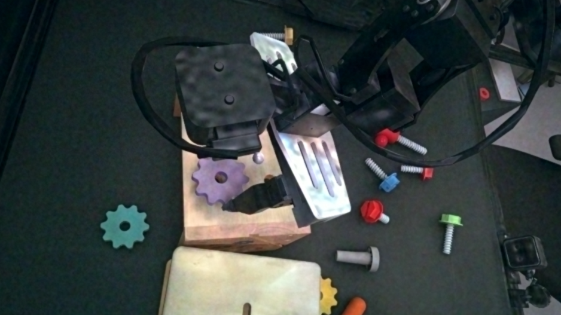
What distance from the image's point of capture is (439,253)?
1.871 ft

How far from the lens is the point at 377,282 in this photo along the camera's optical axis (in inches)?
20.51

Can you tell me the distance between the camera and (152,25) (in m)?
0.567

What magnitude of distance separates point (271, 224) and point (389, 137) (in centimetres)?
31.2

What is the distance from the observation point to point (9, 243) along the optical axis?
40.6 cm

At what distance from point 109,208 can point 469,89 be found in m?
0.673

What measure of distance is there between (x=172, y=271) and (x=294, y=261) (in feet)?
0.392

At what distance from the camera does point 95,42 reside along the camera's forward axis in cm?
52.8

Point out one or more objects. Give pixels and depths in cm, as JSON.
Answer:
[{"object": "grey bolt", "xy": [369, 257], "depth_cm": 50.4}, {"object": "green headed screw", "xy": [451, 222], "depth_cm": 56.1}, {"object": "orange handled screwdriver", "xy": [353, 306], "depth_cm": 47.8}, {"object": "blue headed toy screw", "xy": [389, 180], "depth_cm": 55.8}]

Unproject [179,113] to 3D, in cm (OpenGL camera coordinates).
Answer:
(-13.9, 6.1, -51.4)

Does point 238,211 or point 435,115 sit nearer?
point 238,211

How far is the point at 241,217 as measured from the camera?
364mm

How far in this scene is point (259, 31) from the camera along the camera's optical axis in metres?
0.627

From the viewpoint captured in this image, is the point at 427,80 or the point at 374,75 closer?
the point at 374,75

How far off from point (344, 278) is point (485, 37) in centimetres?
37.9

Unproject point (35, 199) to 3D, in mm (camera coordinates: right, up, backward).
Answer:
(-282, -49, -430)

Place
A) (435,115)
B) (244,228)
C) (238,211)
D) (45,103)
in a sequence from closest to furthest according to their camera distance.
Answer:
(238,211) → (244,228) → (45,103) → (435,115)

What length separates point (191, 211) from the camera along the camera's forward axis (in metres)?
0.351
